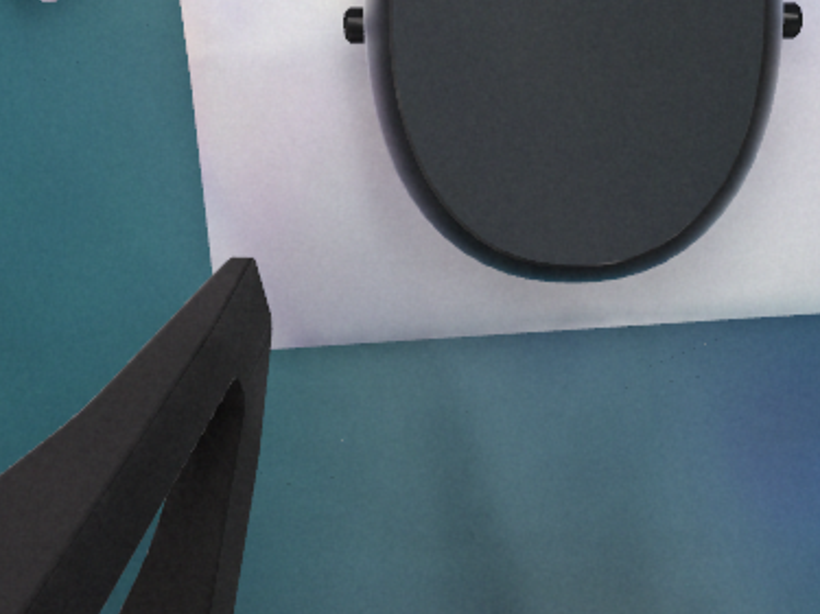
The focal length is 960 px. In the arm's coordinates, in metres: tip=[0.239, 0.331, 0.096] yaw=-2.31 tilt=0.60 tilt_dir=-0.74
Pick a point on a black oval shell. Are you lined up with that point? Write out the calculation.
Black oval shell: at (554, 127)
Spot straight below the gripper: (587, 225)
Gap right in the image ≈ -0.006 m
Gap up in the image ≈ 0.017 m
Image right, in the arm's axes = (cos(yaw), sin(yaw)) = (cos(-2.31), sin(-2.31)) = (-0.674, -0.739)
Image up, in the arm's axes = (-sin(yaw), cos(yaw)) = (0.739, -0.674)
Move = gap right × image right + gap up × image up = -0.006 × (-0.674, -0.739) + 0.017 × (0.739, -0.674) = (0.017, -0.007) m
Target = tip + move = (0.239, 0.331) + (0.017, -0.007) = (0.256, 0.324) m
Distance to move = √(0.017² + (-0.007)²) = 0.018 m
Lined up (within 0.02 m)? 0.018 < 0.02, so yes
